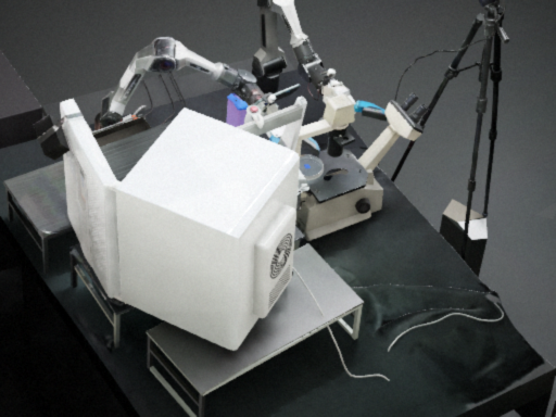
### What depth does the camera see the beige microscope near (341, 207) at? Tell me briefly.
About 5.07 metres from the camera.

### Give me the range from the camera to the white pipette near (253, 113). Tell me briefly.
That's 4.64 metres.

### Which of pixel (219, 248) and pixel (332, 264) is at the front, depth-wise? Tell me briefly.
That would be pixel (219, 248).

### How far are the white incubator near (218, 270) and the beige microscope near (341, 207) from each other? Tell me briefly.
Roughly 0.84 metres in a straight line.

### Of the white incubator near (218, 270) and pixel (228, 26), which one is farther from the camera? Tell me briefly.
It's pixel (228, 26).

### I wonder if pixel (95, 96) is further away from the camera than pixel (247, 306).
yes

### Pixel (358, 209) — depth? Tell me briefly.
Roughly 5.09 metres from the viewpoint.

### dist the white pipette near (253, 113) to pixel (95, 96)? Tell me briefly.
About 0.97 metres, straight-line.

